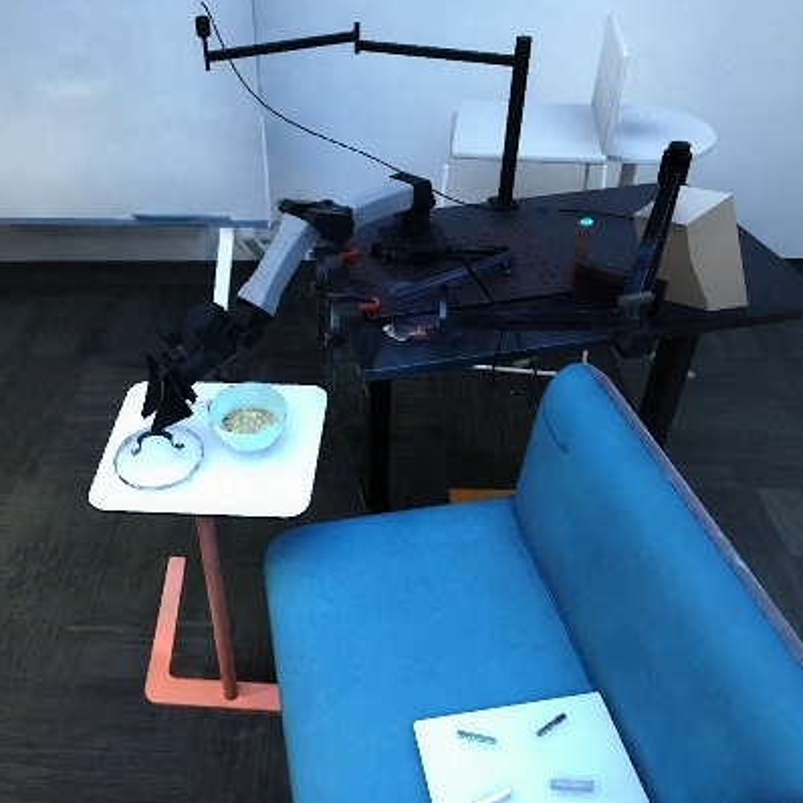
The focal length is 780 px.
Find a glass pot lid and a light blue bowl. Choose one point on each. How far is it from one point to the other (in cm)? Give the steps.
Glass pot lid: at (138, 461), depth ~ 143.0 cm
Light blue bowl: at (253, 396), depth ~ 152.9 cm
Offset in the image plane ~ 23.4 cm
Depth offset = 152.9 - 143.0 = 9.9 cm
Total distance = sqrt(offset in the image plane**2 + depth offset**2) = sqrt(23.4**2 + 9.9**2) = 25.4 cm
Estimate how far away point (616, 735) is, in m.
1.176
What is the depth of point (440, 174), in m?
2.977
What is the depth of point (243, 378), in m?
2.641
